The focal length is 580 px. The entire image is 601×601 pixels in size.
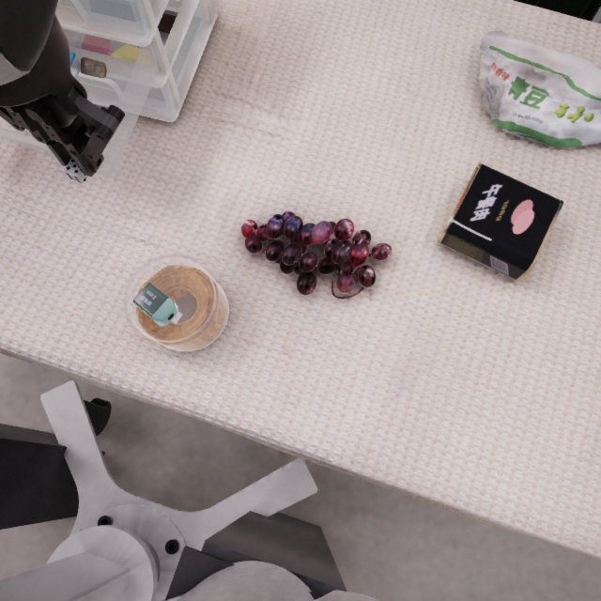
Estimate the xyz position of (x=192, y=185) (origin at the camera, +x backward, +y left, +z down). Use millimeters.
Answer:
(-654, 121, -130)

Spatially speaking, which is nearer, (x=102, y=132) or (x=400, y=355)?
(x=102, y=132)

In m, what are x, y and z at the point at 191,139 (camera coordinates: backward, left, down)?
(-0.672, 0.127, -0.187)

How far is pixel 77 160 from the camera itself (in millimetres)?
471

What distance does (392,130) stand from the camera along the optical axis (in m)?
0.68

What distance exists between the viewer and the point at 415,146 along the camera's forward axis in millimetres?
669

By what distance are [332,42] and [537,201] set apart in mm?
319

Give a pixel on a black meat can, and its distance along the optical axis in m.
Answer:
[500,214], 0.587 m

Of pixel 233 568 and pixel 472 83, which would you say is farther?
pixel 472 83

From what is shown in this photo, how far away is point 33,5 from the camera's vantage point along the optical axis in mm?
219

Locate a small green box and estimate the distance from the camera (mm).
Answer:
(149, 292), 524 mm

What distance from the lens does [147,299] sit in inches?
20.54

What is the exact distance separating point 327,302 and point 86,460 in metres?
0.69

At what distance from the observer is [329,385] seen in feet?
1.93

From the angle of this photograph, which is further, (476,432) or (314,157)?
(314,157)

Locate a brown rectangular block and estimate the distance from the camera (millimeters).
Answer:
[86,68], 607 millimeters

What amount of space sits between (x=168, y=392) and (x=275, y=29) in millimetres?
459

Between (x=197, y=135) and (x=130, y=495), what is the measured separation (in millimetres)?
688

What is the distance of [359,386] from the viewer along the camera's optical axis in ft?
1.93

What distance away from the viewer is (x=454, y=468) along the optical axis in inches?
22.22
